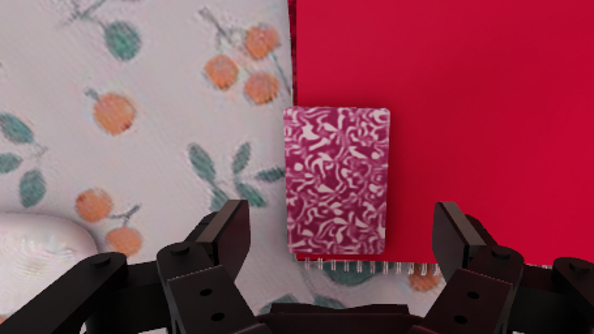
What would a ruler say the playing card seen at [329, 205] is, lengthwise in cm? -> about 8.7 cm
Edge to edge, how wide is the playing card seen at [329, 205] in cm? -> about 5.7 cm
